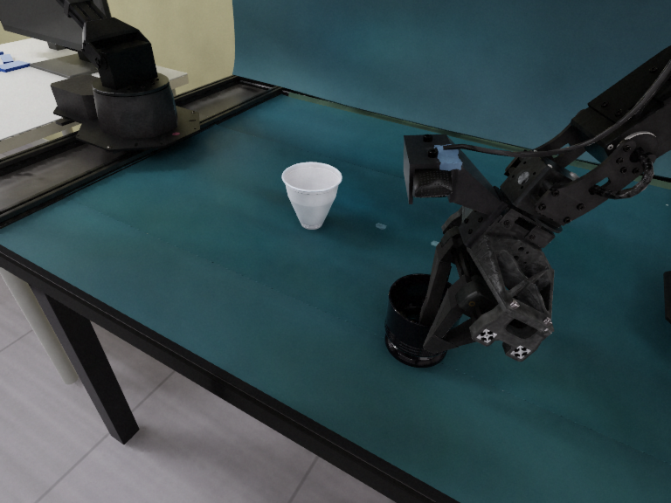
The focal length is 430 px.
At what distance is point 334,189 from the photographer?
0.567 metres

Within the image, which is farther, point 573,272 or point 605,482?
point 573,272

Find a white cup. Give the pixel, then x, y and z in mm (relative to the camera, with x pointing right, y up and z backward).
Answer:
(313, 198), at (-29, 69, -561)

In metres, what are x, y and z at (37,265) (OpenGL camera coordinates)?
(-0.371, -0.017, -0.536)

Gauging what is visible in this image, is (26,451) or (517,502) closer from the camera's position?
(517,502)

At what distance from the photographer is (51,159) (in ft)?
2.496

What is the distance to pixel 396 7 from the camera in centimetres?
84.6

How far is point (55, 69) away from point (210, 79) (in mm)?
484

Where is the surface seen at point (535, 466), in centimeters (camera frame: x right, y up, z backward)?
(16.8, -18.1, -36.3)

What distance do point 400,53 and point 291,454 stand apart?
3.223 ft

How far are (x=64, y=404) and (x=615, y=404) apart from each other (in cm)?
130.4

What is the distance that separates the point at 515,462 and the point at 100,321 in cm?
45.1

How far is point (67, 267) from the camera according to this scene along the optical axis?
21.06 inches

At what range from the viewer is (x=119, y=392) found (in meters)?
1.014

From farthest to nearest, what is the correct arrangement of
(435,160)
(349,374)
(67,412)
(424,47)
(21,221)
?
(67,412) > (424,47) > (21,221) > (349,374) > (435,160)

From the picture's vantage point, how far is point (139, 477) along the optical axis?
3.427 ft

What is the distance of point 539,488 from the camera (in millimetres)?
349

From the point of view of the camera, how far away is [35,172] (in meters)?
0.723
